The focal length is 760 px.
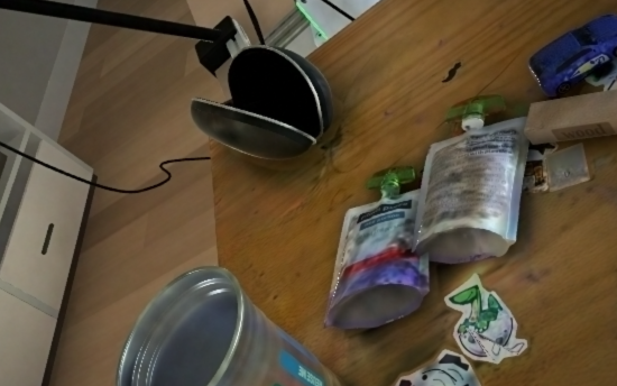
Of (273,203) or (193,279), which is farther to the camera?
(273,203)

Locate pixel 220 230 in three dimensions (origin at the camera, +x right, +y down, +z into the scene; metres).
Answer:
(-0.080, 0.034, 0.693)

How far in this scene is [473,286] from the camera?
1.561 feet

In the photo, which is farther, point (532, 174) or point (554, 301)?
point (532, 174)

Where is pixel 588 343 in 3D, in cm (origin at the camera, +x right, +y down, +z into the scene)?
(15.0, 8.1, 40.8)

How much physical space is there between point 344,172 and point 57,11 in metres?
0.82

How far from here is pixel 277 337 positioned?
442 mm

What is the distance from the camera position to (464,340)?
1.506ft

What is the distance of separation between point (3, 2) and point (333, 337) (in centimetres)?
92.4

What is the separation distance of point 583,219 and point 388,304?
0.14 metres

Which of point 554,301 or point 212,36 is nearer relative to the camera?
point 554,301

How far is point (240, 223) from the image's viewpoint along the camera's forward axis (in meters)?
0.68

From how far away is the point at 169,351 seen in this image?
1.556 feet

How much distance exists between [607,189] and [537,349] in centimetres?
10.7

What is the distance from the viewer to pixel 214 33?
4.784ft

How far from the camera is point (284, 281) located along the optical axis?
0.60m

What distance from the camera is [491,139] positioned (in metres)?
0.52
